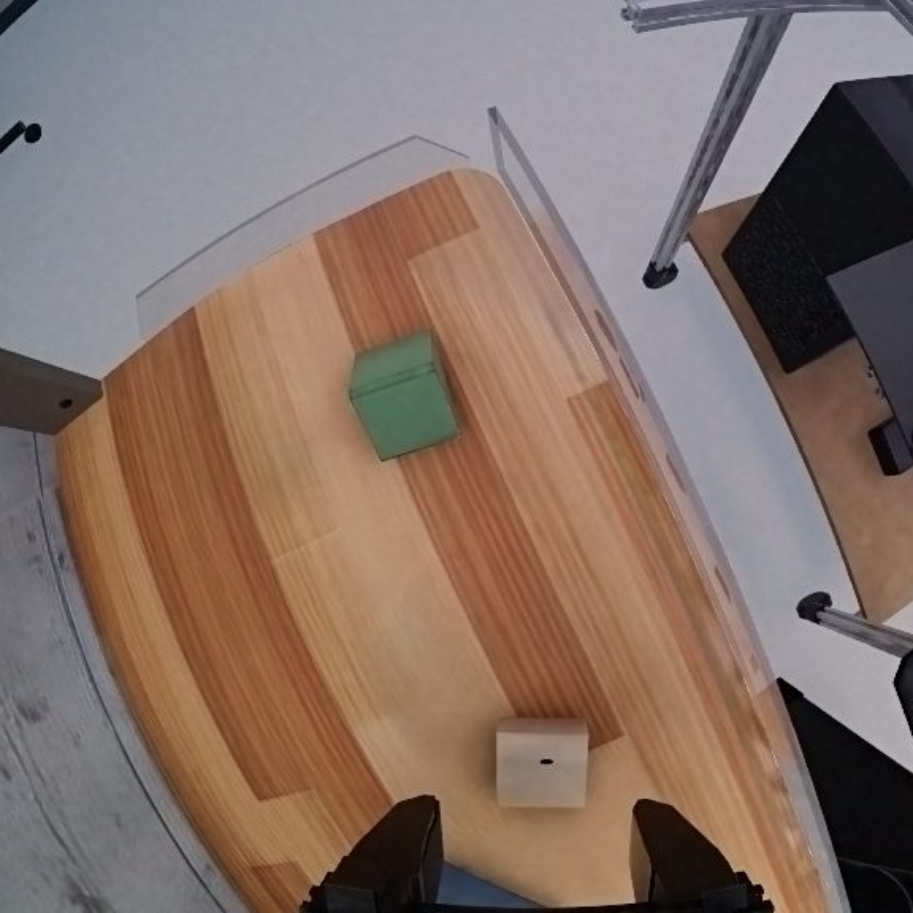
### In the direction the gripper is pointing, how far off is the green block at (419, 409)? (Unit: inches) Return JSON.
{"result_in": 1.3}

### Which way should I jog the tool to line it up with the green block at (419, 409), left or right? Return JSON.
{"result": "left"}

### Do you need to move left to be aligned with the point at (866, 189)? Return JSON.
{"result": false}

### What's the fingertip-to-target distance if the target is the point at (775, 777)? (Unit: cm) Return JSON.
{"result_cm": 10.2}

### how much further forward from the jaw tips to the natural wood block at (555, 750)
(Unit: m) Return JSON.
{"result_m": 0.030}

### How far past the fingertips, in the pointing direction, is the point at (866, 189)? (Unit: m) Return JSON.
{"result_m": 0.146}

